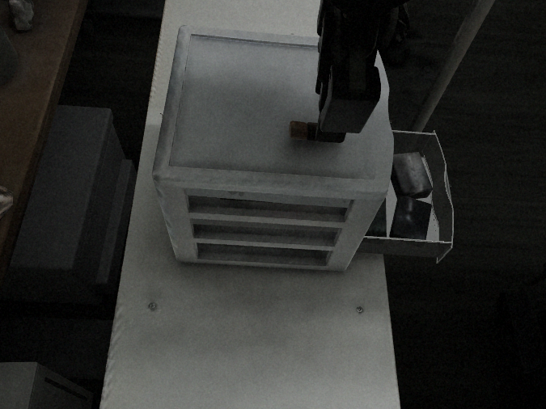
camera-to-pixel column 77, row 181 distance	4.0 ft
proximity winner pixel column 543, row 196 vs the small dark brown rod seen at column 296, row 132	the small dark brown rod seen at column 296, row 132
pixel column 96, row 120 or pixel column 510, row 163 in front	pixel column 96, row 120
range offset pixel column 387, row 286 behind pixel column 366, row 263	2.9 ft
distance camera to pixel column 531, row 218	5.2 ft
